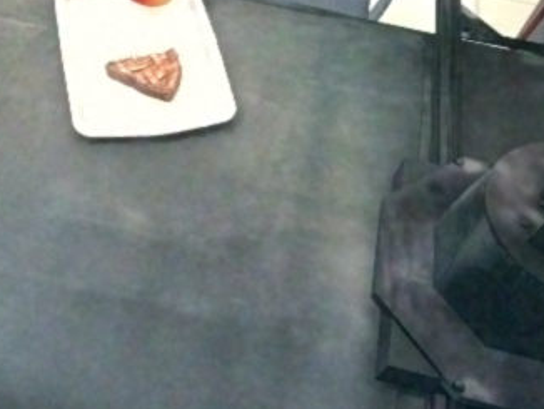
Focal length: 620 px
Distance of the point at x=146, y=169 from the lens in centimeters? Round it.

53

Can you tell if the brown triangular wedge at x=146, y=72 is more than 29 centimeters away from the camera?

Yes.

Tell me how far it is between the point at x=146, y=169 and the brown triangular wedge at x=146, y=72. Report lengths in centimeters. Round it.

10

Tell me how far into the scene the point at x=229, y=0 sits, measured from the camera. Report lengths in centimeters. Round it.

67

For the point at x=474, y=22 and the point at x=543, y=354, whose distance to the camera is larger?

point at x=474, y=22

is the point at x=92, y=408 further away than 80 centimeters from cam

No.

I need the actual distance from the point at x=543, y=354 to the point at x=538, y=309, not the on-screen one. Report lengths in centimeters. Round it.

5

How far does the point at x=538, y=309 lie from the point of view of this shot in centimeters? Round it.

39

